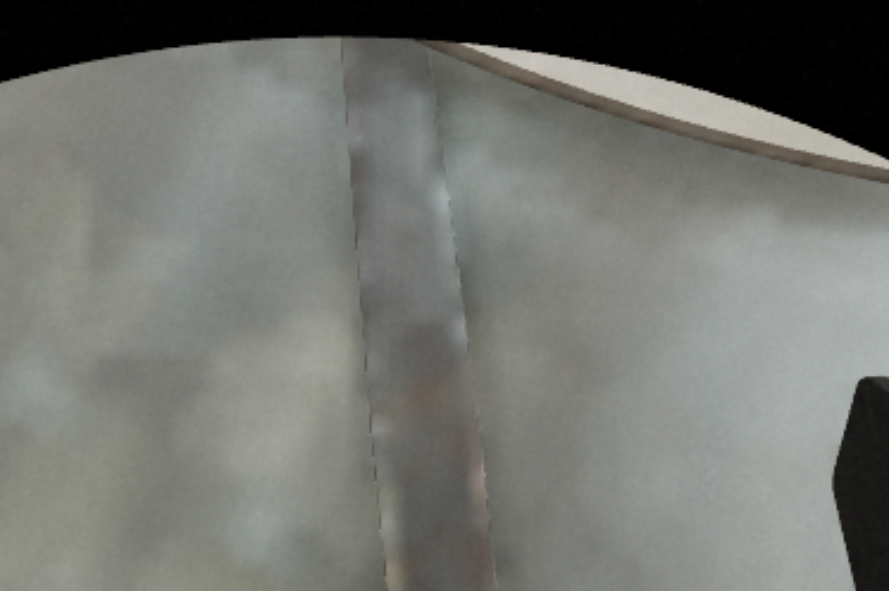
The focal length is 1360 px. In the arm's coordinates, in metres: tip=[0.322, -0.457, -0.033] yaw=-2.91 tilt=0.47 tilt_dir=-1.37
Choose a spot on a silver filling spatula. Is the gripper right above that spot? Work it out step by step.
Silver filling spatula: at (401, 299)
Spot straight below the gripper: (371, 341)
Gap right in the image ≈ 0.005 m
Gap up in the image ≈ 0.006 m
Image right, in the arm's axes = (cos(yaw), sin(yaw)) = (cos(-2.91), sin(-2.91)) = (-0.973, -0.230)
Image up, in the arm's axes = (-sin(yaw), cos(yaw)) = (0.230, -0.973)
Move = gap right × image right + gap up × image up = 0.005 × (-0.973, -0.230) + 0.006 × (0.230, -0.973) = (-0.003, -0.007) m
Target = tip + move = (0.322, -0.457) + (-0.003, -0.007) = (0.319, -0.464) m
Length of the move = √((-0.003)² + (-0.007)²) = 0.008 m
Lined up (within 0.02 m)? 0.008 < 0.02, so yes
